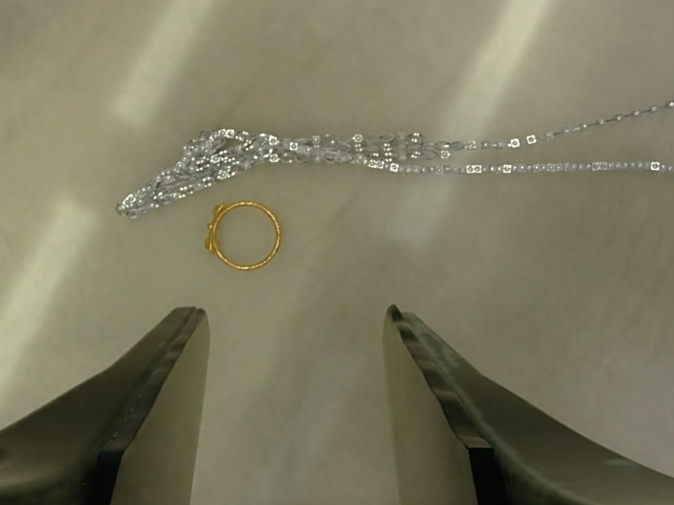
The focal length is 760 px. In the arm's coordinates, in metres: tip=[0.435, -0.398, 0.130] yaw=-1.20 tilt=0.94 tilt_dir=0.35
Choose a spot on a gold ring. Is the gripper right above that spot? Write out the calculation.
Gold ring: at (216, 213)
Spot straight below the gripper: (286, 293)
Error right in the image ≈ -0.020 m
Error up in the image ≈ 0.023 m
Image right, in the arm's axes = (cos(yaw), sin(yaw)) = (cos(-1.20), sin(-1.20)) = (0.362, -0.932)
Image up, in the arm's axes = (-sin(yaw), cos(yaw)) = (0.932, 0.362)
Move = error right × image right + error up × image up = -0.020 × (0.362, -0.932) + 0.023 × (0.932, 0.362) = (0.014, 0.027) m
Target = tip + move = (0.435, -0.398) + (0.014, 0.027) = (0.449, -0.371) m
Distance to move = √(0.014² + 0.027²) = 0.030 m
Lined up (within 0.02 m)? 0.030 ≥ 0.02, so no
